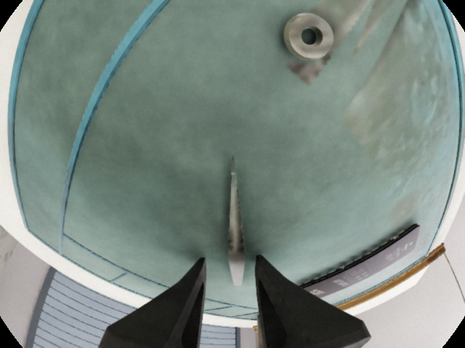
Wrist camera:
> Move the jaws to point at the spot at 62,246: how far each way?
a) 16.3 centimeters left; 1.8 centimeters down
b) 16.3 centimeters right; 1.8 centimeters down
a
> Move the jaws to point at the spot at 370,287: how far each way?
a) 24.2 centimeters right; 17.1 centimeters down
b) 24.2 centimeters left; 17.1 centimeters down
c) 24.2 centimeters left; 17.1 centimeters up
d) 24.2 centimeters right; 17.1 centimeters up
a
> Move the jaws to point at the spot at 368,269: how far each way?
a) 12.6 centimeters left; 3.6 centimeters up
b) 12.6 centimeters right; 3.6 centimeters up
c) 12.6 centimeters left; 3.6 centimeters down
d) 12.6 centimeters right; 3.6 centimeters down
d
